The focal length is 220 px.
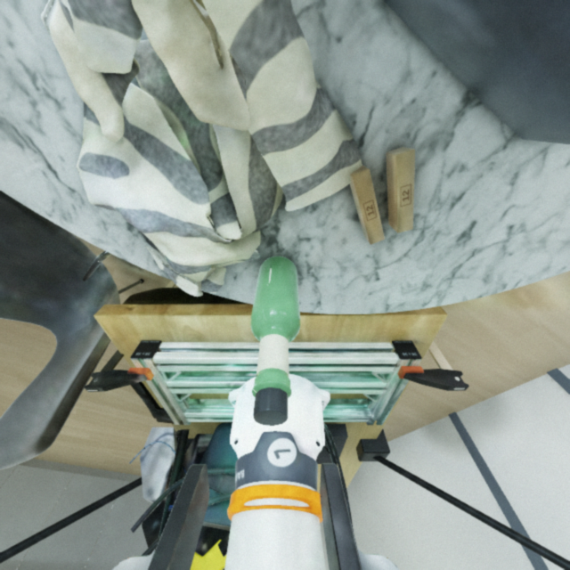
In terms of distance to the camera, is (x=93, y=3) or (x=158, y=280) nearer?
(x=93, y=3)

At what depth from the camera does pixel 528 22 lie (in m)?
0.11

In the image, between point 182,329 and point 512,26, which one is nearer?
point 512,26

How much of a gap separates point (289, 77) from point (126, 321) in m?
0.42

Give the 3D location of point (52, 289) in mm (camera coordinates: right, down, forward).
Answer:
(-717, 12, 687)

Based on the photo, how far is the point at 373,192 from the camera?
20.7 cm

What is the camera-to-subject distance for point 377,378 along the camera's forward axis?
0.43 metres

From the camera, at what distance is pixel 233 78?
122 millimetres

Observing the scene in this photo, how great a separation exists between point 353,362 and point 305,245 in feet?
0.78

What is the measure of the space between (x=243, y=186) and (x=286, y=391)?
0.541 feet

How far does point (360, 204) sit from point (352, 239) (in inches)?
2.13

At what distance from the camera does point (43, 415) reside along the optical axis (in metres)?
0.51

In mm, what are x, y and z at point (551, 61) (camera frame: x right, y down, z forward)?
(139, -117, 116)

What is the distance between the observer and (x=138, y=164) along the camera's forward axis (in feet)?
0.63

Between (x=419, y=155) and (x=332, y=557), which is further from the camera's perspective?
(x=419, y=155)

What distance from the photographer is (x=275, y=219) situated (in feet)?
0.81

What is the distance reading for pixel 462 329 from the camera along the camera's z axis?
4.690ft
